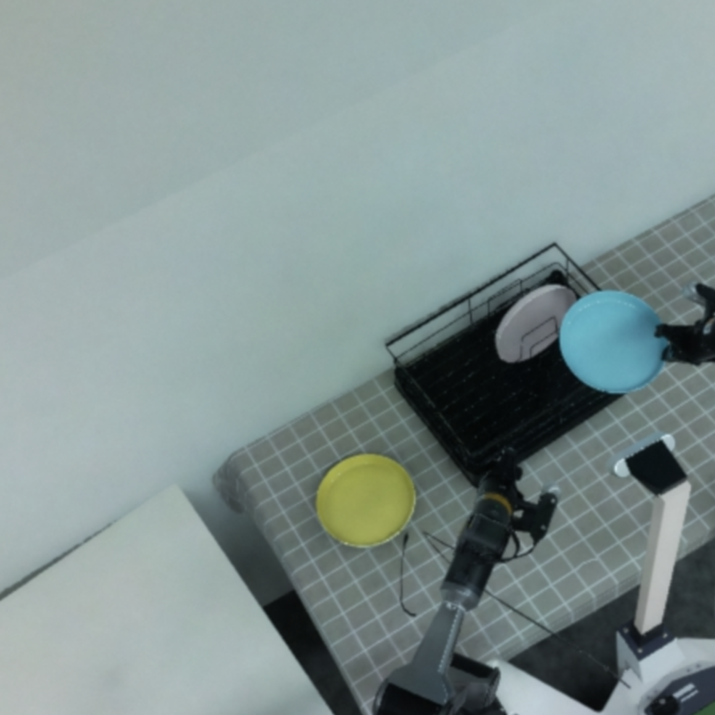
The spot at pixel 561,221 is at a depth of 2.05 metres.
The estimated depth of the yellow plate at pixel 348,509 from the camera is 1.97 metres.
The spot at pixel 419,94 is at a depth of 1.61 metres.
